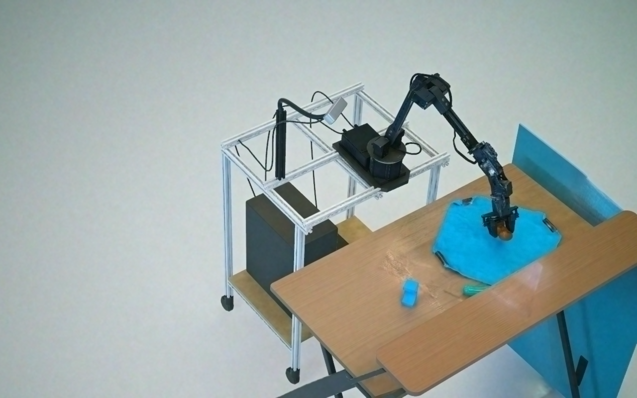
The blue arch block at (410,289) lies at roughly 2.81 m from the camera.
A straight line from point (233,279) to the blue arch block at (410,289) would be 0.97 m long.
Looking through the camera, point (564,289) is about 2.73 m away.
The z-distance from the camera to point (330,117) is 2.85 m.
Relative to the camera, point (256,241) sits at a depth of 3.52 m.
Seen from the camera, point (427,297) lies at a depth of 2.88 m.
